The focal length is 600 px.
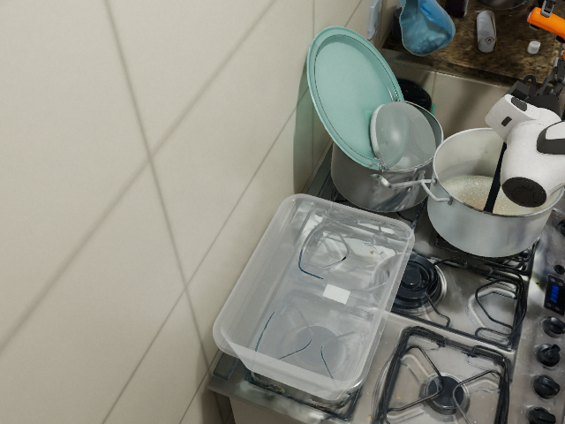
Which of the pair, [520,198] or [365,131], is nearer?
[520,198]

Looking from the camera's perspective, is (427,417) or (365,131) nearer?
(427,417)

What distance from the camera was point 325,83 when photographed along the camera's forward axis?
1.314 meters

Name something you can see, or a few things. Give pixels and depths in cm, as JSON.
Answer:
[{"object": "mesh strainer", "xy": [394, 131], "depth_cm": 133.7}, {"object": "clear plastic box", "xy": [297, 306], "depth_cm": 128.5}, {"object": "blue plastic bag", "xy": [427, 18], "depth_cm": 164.1}, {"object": "round teal plastic tray", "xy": [341, 75], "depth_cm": 136.2}]

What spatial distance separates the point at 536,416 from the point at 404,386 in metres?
0.246

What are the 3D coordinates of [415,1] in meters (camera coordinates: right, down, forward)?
(0.357, -0.566, 1.618)

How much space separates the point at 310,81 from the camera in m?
1.254

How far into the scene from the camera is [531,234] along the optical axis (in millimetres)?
1290

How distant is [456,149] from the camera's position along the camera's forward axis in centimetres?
142.7

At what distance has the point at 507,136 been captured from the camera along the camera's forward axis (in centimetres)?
107.2

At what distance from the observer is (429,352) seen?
124.6 centimetres

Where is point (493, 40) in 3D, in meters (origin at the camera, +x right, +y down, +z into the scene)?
(0.691, -0.561, 1.965)

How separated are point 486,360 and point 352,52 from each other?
749 millimetres

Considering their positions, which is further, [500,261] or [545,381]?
[500,261]

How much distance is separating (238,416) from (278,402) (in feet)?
0.485

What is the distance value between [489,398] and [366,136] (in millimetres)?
608

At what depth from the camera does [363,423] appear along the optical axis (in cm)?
114.6

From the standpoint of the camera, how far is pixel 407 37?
1.717m
